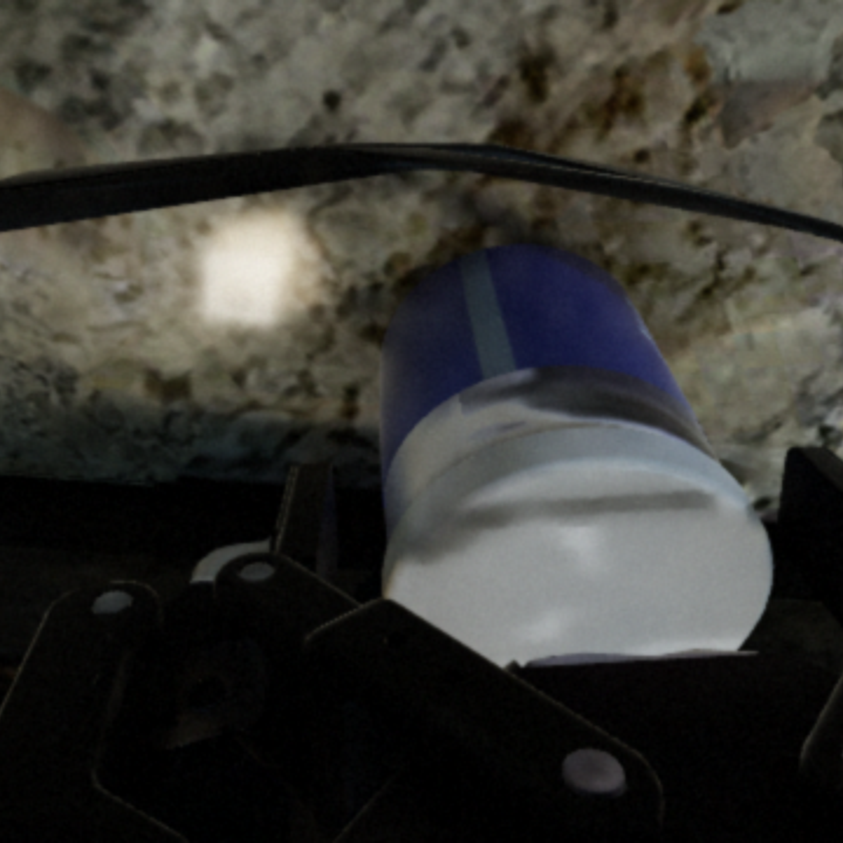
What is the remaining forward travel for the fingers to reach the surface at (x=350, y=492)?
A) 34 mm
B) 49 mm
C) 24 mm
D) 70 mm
B
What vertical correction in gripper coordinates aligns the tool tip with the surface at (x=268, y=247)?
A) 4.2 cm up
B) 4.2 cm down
A
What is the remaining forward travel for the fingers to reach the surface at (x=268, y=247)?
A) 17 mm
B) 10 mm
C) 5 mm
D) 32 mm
D
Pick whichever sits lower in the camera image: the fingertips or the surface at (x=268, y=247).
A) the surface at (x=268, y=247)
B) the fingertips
B
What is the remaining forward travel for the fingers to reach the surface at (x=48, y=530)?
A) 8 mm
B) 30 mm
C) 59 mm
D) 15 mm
B
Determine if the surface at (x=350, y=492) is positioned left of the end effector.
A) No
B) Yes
B
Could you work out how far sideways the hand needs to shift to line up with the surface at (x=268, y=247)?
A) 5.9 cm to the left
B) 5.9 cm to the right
A
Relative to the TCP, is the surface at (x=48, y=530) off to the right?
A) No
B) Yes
A
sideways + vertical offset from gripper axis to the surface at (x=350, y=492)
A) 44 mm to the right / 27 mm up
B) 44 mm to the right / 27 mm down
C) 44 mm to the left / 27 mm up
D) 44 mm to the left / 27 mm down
D
